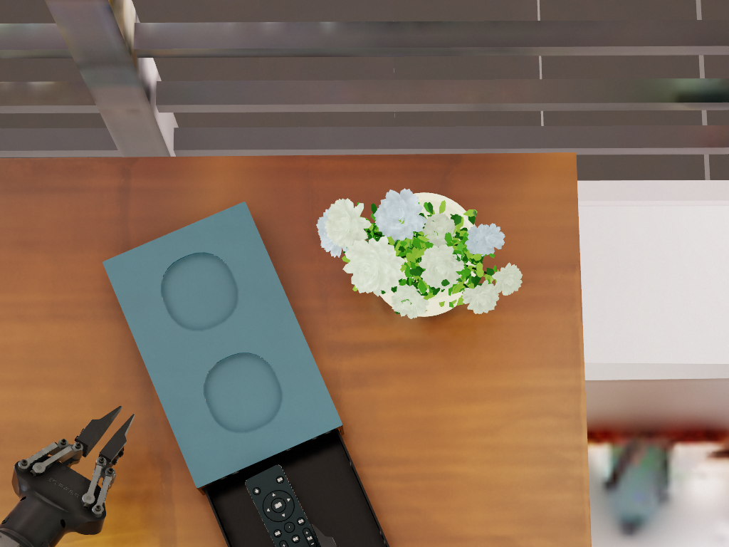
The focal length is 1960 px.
Q1. What distance is there between the point at (x=211, y=320) and the black remote control @ (x=286, y=525)? Use a full sentence.
A1. A string stretched from the point at (x=211, y=320) to the black remote control @ (x=286, y=525) would measure 0.21 m.

Q2. Estimate, in the real 3D scene, the distance from the point at (x=176, y=275) to the point at (x=233, y=387). Use a full sentence.
A2. The point at (x=176, y=275) and the point at (x=233, y=387) sit about 0.12 m from each other.

Q3. distance from camera to the point at (x=233, y=387)? Tell me briefly.
A3. The point at (x=233, y=387) sits 1.84 m from the camera.

Q4. the depth at the point at (x=337, y=506)? Tell me briefly.
A4. The point at (x=337, y=506) sits 1.87 m from the camera.

Q5. Estimate the true distance between the point at (x=389, y=293) and the white pot @ (x=406, y=235). Use a full sentence.
A5. Measured point to point, the point at (x=389, y=293) and the white pot @ (x=406, y=235) are 0.09 m apart.

Q6. Along the viewing direction, how far away is the white pot @ (x=406, y=235)? Use a full sentence.
A6. The camera is separated from the white pot @ (x=406, y=235) by 1.79 m.

Q7. Please report the distance between the lens and the black remote control @ (x=286, y=525). Tell me briefly.
A7. The black remote control @ (x=286, y=525) sits 1.78 m from the camera.

